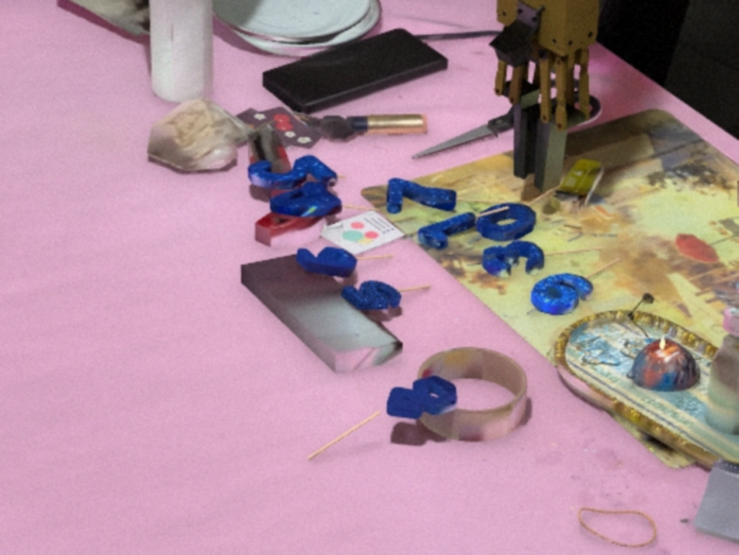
Estimate depth: the blue number eight. Roughly is fine.
2.1 meters
Could you tell me how far apart the tape roll located at (471, 425) and the blue glitter number zero located at (513, 229) really are? Roughly is fine.
0.3 meters
i need the depth for the blue glitter number nine
Roughly is fine.
2.3 meters
Which object lies further away from the lens, the black rectangular slab located at (390, 62) or the tape roll located at (471, 425)?
The black rectangular slab
